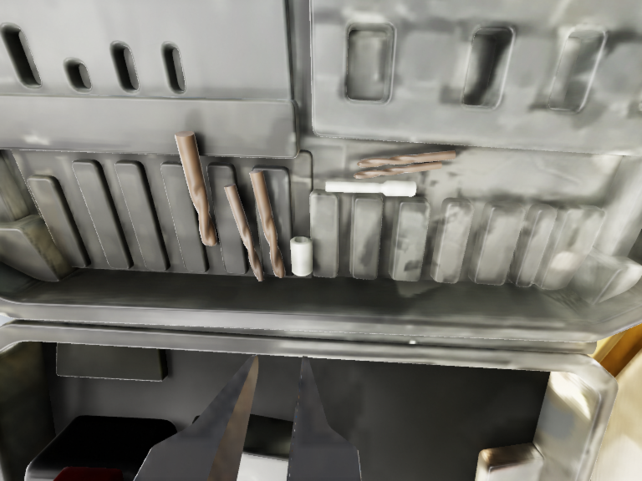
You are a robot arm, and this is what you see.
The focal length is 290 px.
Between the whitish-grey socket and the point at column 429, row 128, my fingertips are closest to the whitish-grey socket.
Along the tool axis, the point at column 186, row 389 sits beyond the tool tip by 5.7 cm.
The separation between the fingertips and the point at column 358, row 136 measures 8.3 cm.
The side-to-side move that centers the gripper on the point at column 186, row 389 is 6.5 cm left.
